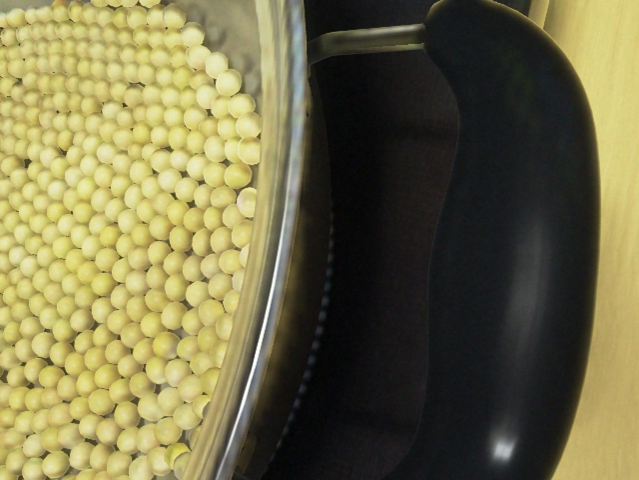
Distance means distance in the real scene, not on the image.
**Next, the distance between pixel (461, 410) and pixel (127, 75).**
I'd say 17.5 cm.

**For this image, determine the depth of pixel (127, 75).**
Roughly 22.4 cm from the viewpoint.

**Of pixel (32, 194) and pixel (556, 45), which sits deeper in the scene?**
I'd go with pixel (32, 194).

**Let me check the distance from pixel (238, 329) to pixel (556, 45).**
The distance is about 6.1 cm.

**Which is at less depth: pixel (238, 329) or pixel (316, 342)?**
Should be pixel (238, 329).

